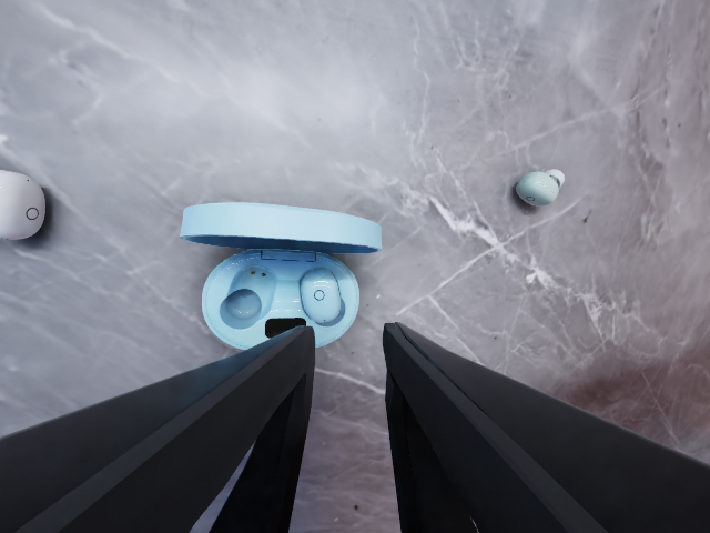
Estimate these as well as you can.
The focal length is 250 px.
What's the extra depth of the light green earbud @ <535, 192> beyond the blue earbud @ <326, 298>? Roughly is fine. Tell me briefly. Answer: 3 centimeters more distance.
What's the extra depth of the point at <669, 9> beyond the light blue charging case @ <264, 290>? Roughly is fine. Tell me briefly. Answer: 5 centimeters more distance.
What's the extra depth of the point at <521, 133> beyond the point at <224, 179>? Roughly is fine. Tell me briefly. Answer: 4 centimeters more distance.
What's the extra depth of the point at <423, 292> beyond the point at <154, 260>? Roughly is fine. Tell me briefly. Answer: 4 centimeters more distance.
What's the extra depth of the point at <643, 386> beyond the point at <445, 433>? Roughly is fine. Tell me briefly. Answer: 18 centimeters more distance.
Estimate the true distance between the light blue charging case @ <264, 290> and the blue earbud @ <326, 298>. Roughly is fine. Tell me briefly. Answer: Just about 3 centimeters.
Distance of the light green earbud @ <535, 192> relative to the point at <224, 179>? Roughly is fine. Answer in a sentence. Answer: It comes to 15 centimeters.
